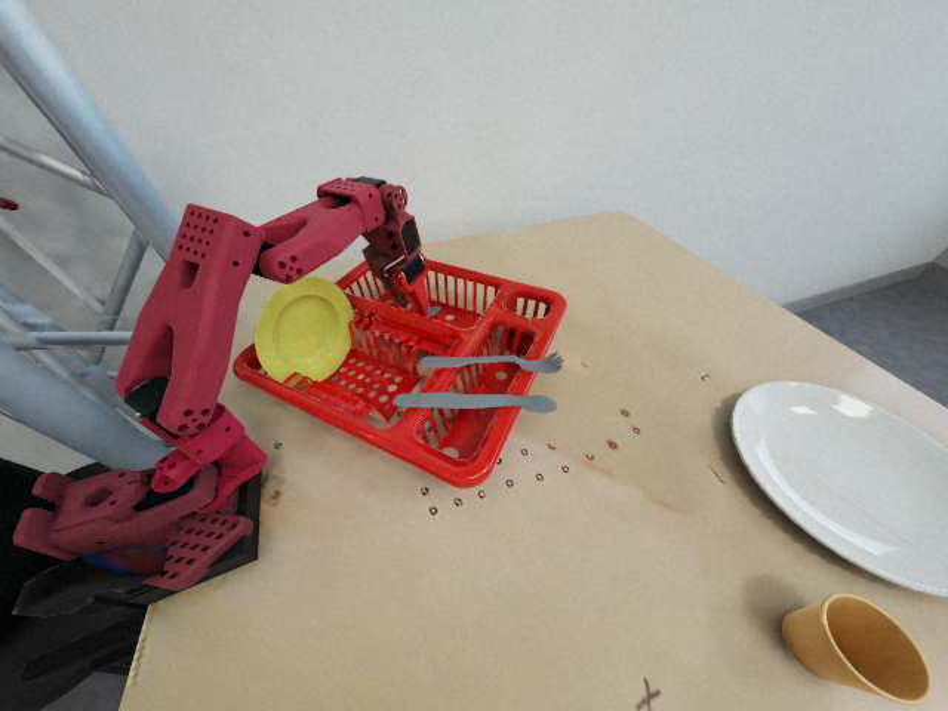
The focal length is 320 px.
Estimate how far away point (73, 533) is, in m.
0.21
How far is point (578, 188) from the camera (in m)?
0.75
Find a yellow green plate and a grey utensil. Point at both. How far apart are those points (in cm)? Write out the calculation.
Yellow green plate: at (286, 345), depth: about 35.3 cm
Grey utensil: at (427, 400), depth: about 29.2 cm
Difference in the image plane: about 17.3 cm
Depth difference = 35.3 - 29.2 = 6.1 cm
Straight-line distance = sqrt(difference in the image plane^2 + depth difference^2) = sqrt(17.3^2 + 6.1^2) = 18.3 cm
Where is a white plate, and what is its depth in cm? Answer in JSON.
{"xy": [859, 513], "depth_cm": 28.2}
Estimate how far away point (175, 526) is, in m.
0.26
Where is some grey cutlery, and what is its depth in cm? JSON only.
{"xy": [427, 362], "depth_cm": 32.5}
